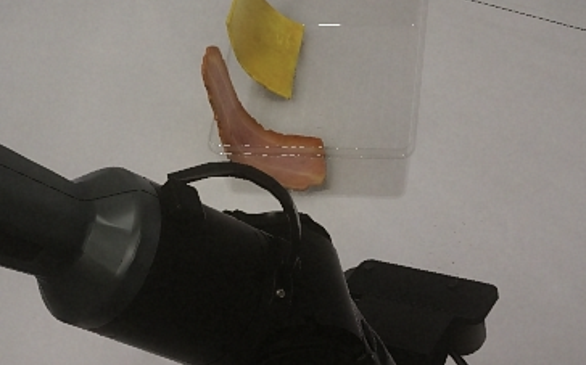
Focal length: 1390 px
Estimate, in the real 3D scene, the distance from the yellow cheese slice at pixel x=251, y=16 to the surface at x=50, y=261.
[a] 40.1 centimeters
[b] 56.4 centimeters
[b] 56.4 centimeters
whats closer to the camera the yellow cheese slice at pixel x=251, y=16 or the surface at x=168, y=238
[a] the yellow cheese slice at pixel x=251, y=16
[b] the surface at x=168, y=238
[b] the surface at x=168, y=238
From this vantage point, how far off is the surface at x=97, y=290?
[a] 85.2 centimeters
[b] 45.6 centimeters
[b] 45.6 centimeters
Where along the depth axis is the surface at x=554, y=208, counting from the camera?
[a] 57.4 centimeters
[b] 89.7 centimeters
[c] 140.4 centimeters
[b] 89.7 centimeters
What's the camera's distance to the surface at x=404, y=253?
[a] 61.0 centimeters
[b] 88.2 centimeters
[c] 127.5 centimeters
[b] 88.2 centimeters
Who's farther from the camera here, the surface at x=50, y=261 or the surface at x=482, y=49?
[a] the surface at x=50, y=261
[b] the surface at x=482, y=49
[b] the surface at x=482, y=49
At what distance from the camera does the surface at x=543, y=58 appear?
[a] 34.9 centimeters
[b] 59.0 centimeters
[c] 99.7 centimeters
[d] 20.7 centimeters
[c] 99.7 centimeters
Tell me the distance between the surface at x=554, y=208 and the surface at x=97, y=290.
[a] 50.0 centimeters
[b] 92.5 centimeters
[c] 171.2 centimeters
[a] 50.0 centimeters
